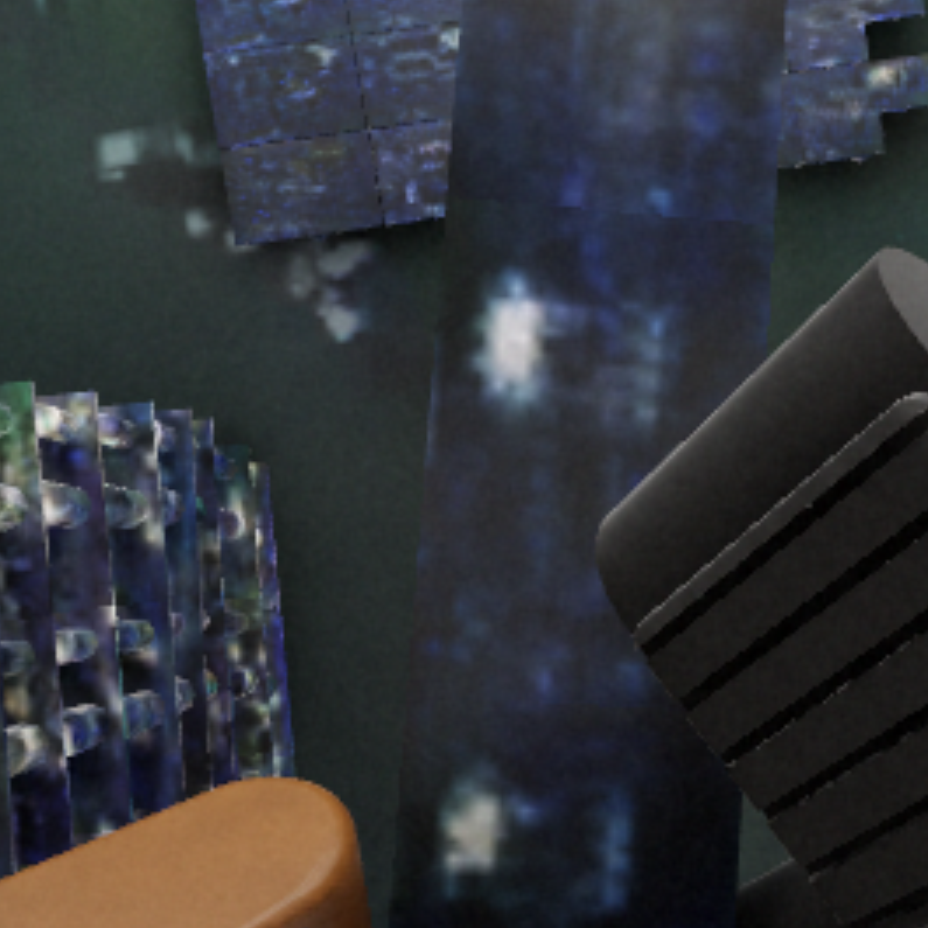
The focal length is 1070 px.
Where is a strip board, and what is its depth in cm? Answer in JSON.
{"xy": [267, 201], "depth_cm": 29.2}
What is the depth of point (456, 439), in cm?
8.6
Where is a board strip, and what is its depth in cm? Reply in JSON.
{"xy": [810, 127], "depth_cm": 30.7}
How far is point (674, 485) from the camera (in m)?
0.058
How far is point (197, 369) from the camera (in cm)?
29.9
